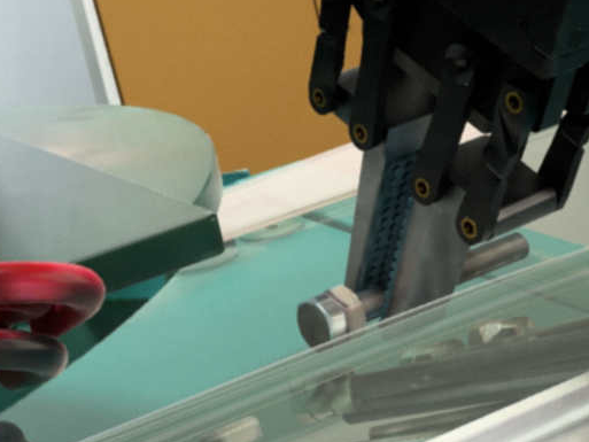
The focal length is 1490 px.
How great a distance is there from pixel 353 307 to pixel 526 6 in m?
0.130

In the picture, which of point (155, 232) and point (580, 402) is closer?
point (155, 232)

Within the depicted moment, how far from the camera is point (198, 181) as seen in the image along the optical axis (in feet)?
1.232

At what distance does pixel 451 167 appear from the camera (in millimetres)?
423

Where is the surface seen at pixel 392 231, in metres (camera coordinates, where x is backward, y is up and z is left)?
(-0.472, -0.003, -0.031)

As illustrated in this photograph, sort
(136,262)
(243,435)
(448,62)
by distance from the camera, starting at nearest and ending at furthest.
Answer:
(136,262) < (243,435) < (448,62)

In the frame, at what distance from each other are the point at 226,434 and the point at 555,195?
126 mm

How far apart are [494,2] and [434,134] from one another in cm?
5.2

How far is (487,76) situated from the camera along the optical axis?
409mm

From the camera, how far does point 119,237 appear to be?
303 millimetres

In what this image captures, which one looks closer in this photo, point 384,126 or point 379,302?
point 384,126

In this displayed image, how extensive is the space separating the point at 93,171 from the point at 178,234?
7.9 centimetres

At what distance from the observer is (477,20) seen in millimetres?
387

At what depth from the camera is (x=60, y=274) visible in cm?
19.7

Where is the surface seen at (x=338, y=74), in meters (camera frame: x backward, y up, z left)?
(-0.449, 0.044, -0.013)

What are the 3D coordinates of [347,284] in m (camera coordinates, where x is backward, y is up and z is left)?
(-0.486, -0.021, -0.017)

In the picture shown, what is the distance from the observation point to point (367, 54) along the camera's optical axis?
1.416 feet

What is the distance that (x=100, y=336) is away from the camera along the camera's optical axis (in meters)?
0.301

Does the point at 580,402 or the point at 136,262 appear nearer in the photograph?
the point at 136,262

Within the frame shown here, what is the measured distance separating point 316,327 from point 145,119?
0.086m

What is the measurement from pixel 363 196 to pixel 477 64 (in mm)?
81

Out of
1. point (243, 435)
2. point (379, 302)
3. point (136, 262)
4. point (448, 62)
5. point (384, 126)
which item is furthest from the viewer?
point (379, 302)

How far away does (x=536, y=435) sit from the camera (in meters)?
0.406
